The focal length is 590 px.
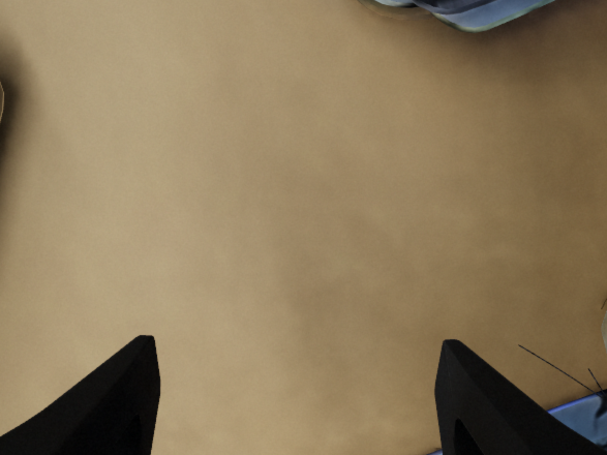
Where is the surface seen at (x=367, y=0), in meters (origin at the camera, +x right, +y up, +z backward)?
(0.018, 0.063, -0.166)

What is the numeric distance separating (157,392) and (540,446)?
0.072 m

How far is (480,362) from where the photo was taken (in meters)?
0.100

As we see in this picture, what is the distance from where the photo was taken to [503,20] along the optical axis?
15.4 centimetres

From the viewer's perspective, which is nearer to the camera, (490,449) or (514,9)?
(490,449)

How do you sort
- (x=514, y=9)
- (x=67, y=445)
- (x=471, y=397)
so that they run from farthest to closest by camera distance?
(x=514, y=9)
(x=471, y=397)
(x=67, y=445)

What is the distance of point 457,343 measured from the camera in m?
0.109

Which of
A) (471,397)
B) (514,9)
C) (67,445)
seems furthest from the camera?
(514,9)

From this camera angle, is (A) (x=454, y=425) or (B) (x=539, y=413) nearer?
(B) (x=539, y=413)

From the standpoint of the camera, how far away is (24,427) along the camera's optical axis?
3.00 inches

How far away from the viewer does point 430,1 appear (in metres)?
0.154

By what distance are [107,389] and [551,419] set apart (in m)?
0.063

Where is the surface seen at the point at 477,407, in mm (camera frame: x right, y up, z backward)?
(27, -28, -92)

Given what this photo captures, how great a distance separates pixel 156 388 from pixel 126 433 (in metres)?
0.013

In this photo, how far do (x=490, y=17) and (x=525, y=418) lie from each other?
4.36 inches

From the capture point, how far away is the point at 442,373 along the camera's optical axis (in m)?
0.113

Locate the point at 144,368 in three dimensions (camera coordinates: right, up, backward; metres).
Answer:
(-0.028, -0.025, -0.105)

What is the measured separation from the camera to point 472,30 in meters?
0.157

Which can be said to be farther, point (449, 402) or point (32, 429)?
point (449, 402)

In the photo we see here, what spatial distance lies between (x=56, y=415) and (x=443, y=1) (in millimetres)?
131

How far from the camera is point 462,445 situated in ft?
0.338

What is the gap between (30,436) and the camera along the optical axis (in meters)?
0.074
